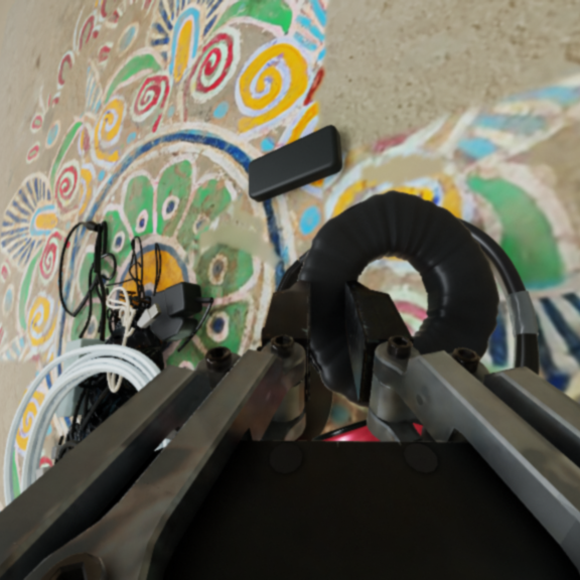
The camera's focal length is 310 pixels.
- Give me the width of the black rectangular bar at x=283, y=168, please. In mm, please.
- Close to 44 mm.
- Okay, and how long is the black rectangular bar at x=283, y=168, in mm?
- 99 mm or so.
- Distance of the small black plug at x=173, y=302 from the lens, in mm?
- Depth: 323 mm.
- How much distance separates the camera from the white cable coil at x=41, y=417, in mm?
- Maybe 311 mm.
